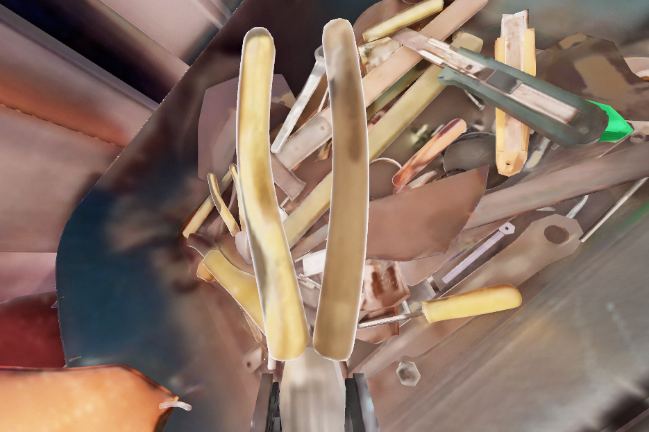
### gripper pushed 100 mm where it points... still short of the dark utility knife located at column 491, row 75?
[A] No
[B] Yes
[B] Yes

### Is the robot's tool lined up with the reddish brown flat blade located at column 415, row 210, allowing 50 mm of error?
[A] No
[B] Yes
[A] No

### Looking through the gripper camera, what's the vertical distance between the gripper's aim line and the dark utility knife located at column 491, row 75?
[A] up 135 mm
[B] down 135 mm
[A] up 135 mm

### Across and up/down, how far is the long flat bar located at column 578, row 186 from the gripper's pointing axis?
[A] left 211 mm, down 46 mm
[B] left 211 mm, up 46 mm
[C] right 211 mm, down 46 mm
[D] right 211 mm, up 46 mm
[D] right 211 mm, up 46 mm

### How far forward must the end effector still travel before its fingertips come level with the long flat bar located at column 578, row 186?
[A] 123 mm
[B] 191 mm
[A] 123 mm

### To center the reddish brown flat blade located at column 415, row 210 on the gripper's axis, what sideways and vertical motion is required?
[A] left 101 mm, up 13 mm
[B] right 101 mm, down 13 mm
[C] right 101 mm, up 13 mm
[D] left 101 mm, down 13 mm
[C] right 101 mm, up 13 mm

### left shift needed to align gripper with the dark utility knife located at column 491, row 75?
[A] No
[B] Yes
[A] No

